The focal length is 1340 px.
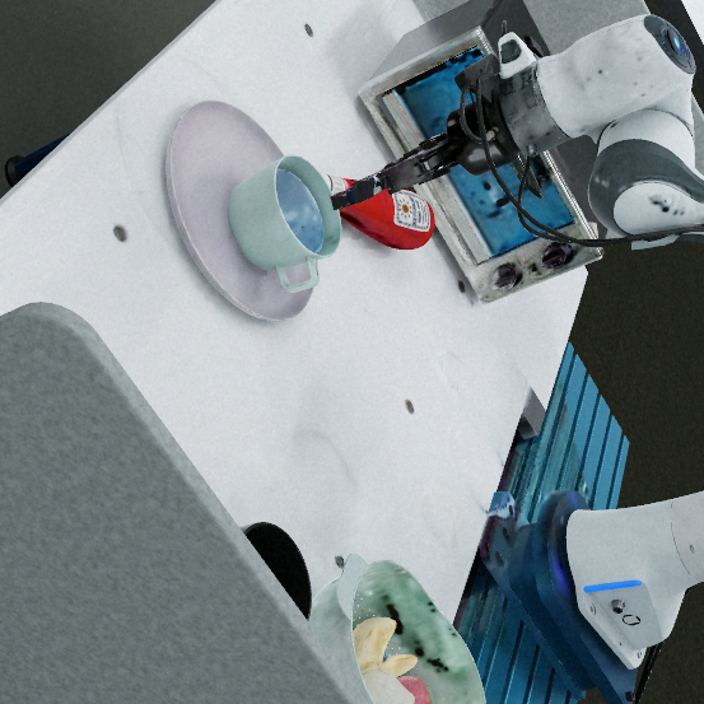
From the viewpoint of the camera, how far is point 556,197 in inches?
74.41

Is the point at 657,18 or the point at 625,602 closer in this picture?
the point at 657,18

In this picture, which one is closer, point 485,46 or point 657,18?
point 657,18

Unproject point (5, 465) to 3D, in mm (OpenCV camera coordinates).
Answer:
(-228, 75, 881)

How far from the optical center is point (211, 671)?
3.076 feet

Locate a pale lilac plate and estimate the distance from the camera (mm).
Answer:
(213, 150), 1551 mm

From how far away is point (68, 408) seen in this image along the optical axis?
83.4 cm

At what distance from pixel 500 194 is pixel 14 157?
0.788 m

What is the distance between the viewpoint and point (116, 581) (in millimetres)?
914

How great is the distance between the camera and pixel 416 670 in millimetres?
1533

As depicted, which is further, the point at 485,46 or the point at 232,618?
the point at 485,46

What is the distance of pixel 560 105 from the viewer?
133.6 cm

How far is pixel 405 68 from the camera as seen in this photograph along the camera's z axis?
1845 millimetres

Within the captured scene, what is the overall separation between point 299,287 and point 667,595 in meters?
0.650

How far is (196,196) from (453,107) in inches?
19.97

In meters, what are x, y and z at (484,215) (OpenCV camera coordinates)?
(0.190, -0.196, 1.932)

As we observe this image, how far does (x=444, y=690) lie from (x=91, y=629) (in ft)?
2.195

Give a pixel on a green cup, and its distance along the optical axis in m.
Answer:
(252, 214), 1.502 m

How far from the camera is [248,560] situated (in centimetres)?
86.8
